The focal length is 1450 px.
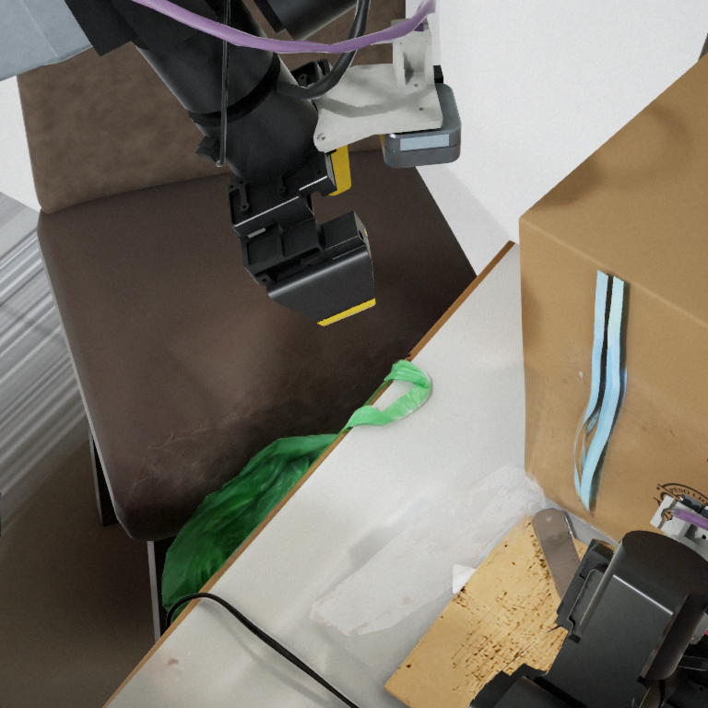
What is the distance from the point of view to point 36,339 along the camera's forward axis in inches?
88.24

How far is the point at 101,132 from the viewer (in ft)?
5.07

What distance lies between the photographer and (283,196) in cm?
77.1

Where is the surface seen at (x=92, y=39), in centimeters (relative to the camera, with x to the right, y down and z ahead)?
(-12.2, -14.7, 67.6)

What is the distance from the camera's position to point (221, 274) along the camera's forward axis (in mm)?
1479

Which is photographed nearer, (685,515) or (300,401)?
(685,515)

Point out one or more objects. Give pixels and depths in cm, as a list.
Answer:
- black cord [313, 675]: 99.4 cm
- clear plastic bags [396, 590]: 103.2 cm

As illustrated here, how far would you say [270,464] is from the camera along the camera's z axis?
4.447ft

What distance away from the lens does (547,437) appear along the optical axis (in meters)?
1.06

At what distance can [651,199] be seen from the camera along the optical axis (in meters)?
0.93

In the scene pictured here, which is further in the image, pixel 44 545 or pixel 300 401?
pixel 44 545

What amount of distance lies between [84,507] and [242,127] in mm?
1370

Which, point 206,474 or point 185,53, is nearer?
point 185,53

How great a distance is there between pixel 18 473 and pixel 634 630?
57.59 inches

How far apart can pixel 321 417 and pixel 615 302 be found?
54.5 cm

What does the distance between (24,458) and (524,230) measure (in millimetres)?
1328

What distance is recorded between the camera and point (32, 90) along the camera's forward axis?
1.50 m

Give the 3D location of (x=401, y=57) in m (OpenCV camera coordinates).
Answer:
(0.025, -0.159, 0.775)
